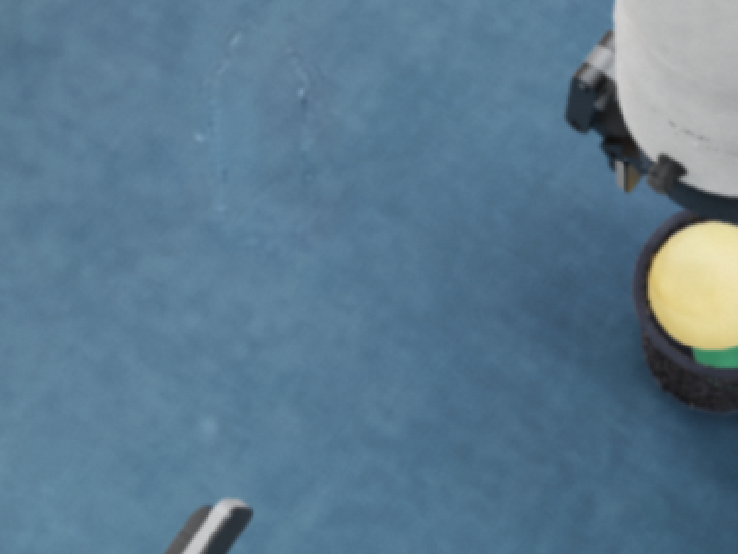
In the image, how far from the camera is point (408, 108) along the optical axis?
0.888 m

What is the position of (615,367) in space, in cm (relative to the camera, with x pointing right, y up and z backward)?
(13.4, -4.9, -81.9)

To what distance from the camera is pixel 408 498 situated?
81.8 cm

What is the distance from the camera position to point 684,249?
2.377 feet

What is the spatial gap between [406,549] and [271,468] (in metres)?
0.088

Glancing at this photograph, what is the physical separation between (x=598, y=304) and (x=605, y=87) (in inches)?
9.93

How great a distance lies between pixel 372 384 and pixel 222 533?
0.308 meters

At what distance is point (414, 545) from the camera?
81.0cm

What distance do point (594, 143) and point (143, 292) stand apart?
0.274 meters

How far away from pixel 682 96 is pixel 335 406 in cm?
42.5

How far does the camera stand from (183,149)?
2.971 feet

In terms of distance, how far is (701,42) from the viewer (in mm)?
401

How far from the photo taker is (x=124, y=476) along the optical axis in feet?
2.790

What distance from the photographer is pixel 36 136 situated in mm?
926

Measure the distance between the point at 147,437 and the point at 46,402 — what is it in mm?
66

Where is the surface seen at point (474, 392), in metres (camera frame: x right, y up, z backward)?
(0.058, -0.064, -0.829)

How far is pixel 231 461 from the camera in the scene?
842mm

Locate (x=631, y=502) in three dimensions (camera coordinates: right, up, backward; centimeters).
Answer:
(13.9, -11.9, -79.6)
